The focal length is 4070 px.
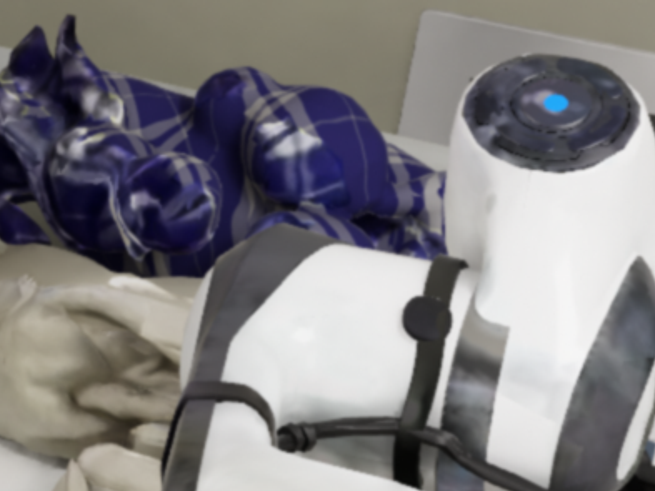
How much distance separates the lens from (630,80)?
2675 mm

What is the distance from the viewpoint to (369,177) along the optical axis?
223.8 centimetres

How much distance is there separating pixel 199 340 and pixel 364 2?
3.729 ft

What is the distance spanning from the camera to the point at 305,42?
105.86 inches

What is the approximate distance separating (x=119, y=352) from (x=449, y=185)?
564 mm

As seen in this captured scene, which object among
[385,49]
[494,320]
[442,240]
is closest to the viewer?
[494,320]

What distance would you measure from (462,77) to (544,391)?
1.16 m

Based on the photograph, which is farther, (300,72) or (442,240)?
(300,72)

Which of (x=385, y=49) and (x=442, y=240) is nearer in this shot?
(x=442, y=240)

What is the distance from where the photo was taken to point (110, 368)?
214.3 centimetres

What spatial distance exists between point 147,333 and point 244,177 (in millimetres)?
181

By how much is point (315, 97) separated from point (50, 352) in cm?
22.6

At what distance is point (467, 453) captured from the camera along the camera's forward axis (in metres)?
1.55

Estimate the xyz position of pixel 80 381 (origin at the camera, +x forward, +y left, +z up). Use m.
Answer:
(2.144, 0.130, -0.072)

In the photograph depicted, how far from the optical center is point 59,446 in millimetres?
2168

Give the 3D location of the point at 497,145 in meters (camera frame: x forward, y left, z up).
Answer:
(1.562, -0.065, 0.038)

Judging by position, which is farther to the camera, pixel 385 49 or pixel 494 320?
pixel 385 49

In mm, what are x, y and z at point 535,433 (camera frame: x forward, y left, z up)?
(1541, -79, -71)

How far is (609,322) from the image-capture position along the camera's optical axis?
5.118ft

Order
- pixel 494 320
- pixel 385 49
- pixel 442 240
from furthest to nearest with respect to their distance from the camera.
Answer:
pixel 385 49 → pixel 442 240 → pixel 494 320

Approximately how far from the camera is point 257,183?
2.25m

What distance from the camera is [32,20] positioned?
270.0 cm

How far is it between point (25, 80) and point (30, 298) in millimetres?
194
